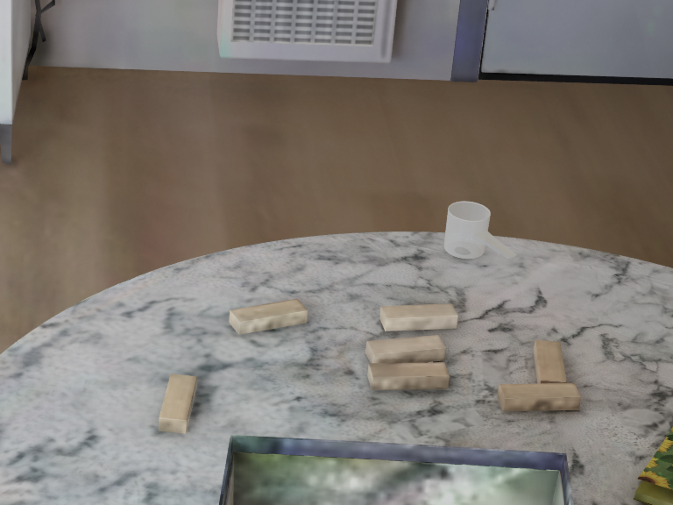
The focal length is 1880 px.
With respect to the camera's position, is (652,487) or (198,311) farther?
(198,311)

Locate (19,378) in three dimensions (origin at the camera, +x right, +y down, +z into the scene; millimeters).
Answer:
(-297, 118, 1762)

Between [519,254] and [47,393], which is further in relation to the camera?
[519,254]

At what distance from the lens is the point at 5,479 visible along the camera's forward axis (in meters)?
1.622

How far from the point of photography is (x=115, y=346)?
1.824 m

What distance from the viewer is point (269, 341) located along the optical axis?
1.855 metres

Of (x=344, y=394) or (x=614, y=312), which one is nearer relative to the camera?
(x=344, y=394)

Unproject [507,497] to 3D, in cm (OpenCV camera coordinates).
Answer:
(14.0, 20.0, 153.1)

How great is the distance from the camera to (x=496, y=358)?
1.862 m

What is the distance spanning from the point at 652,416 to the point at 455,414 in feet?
0.627

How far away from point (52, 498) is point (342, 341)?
38.1 cm

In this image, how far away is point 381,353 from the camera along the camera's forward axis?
5.981 ft

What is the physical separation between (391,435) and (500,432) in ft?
0.341

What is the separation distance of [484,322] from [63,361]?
433mm

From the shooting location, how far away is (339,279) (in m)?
1.976

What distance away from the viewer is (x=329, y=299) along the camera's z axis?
1.937 metres

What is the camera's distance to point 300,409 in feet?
5.753
